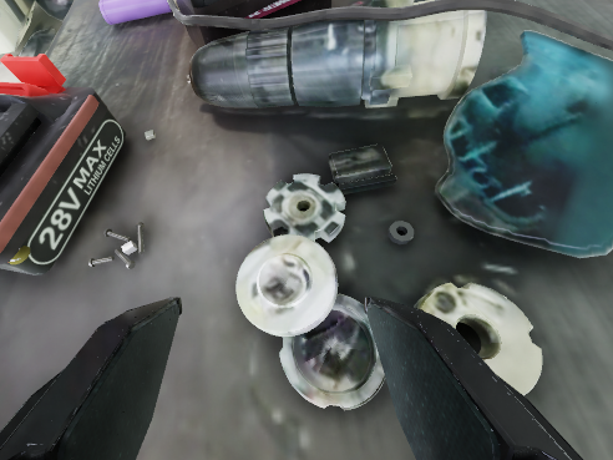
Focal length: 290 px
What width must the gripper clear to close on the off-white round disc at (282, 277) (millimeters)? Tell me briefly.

43 mm, roughly.

